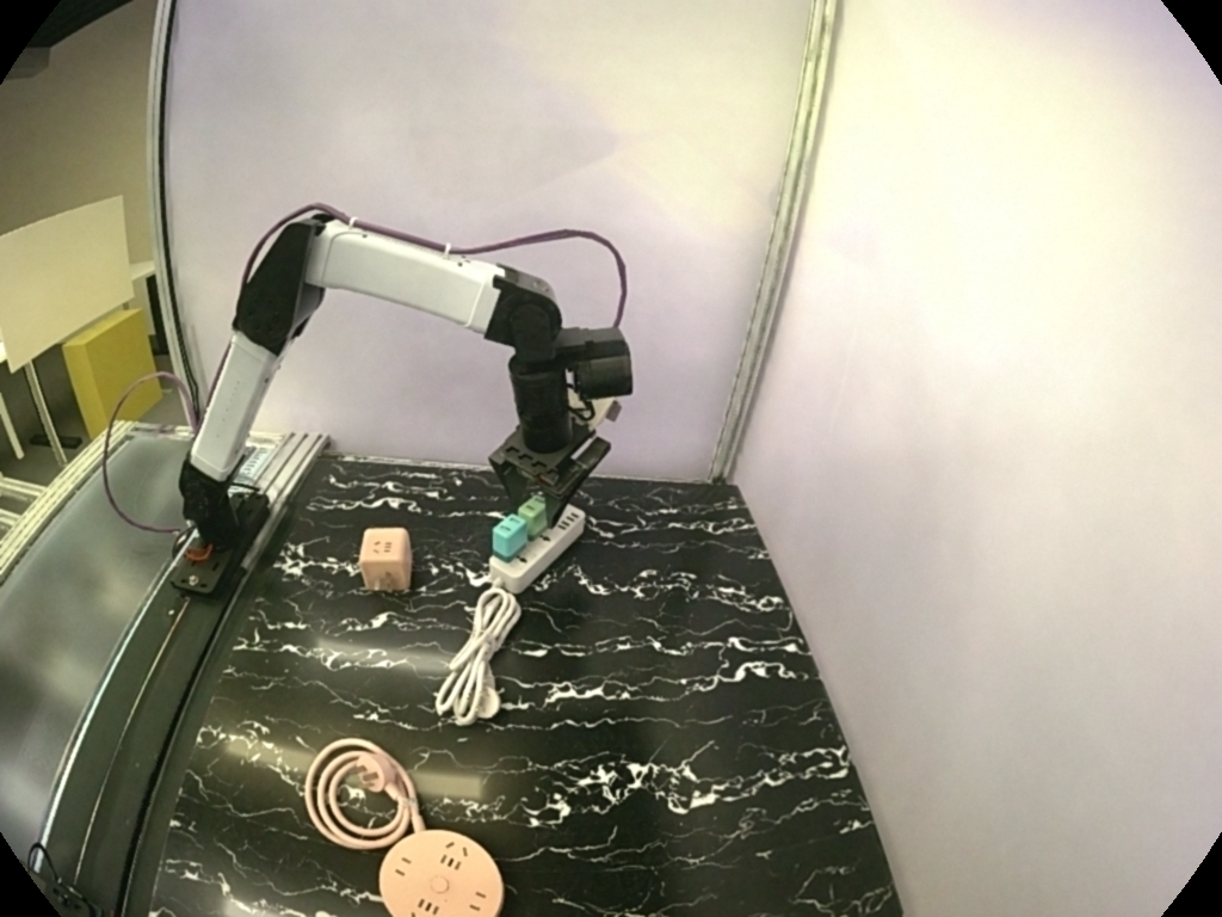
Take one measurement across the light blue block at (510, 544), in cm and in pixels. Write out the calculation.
Real size ≈ 5.8 cm
Opposite edges: (510, 514), (510, 562)
Size in pixels = 562 - 514 = 48 px
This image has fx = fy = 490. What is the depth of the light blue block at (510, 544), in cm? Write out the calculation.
Depth = focal length · real size / size in pixels = 490 · 5.8 / 48 = 59.2 cm
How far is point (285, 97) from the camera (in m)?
0.479
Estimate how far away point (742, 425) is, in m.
0.862
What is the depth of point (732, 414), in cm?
81.6
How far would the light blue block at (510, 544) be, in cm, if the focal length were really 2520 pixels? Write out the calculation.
Depth = focal length · real size / size in pixels = 2520 · 5.8 / 48 = 304.5 cm
